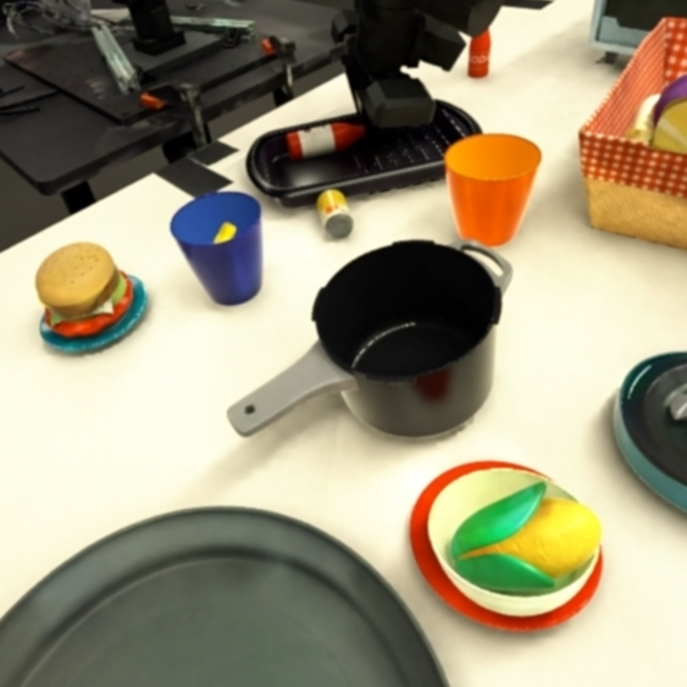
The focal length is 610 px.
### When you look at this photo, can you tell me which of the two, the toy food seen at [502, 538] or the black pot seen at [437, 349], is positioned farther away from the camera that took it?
The black pot.

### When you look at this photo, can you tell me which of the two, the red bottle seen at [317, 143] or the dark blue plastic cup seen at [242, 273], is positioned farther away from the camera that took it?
The red bottle.

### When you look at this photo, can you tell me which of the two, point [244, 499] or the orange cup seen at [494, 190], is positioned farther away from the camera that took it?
The orange cup seen at [494, 190].

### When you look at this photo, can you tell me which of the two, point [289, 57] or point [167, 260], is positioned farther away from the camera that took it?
Point [289, 57].

